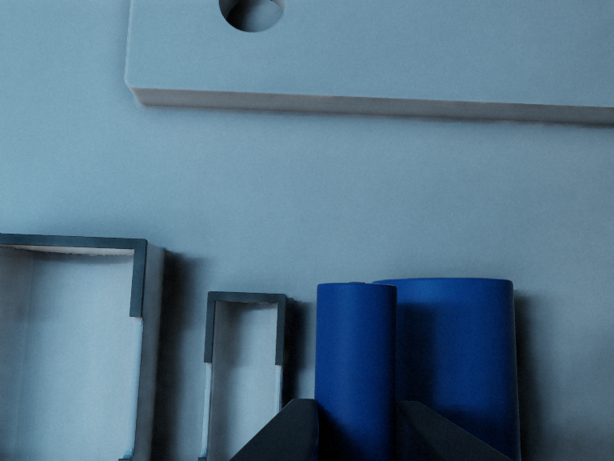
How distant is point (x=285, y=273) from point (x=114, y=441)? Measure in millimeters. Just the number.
58
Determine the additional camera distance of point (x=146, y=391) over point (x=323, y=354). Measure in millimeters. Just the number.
43
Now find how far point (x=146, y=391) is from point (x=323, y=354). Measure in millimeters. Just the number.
62
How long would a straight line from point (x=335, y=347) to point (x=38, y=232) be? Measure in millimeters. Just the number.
97
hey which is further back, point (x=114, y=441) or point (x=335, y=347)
point (x=114, y=441)
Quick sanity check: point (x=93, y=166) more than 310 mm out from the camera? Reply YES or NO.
NO
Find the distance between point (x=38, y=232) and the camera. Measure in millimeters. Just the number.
159
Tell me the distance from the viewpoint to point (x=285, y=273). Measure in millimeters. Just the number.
158
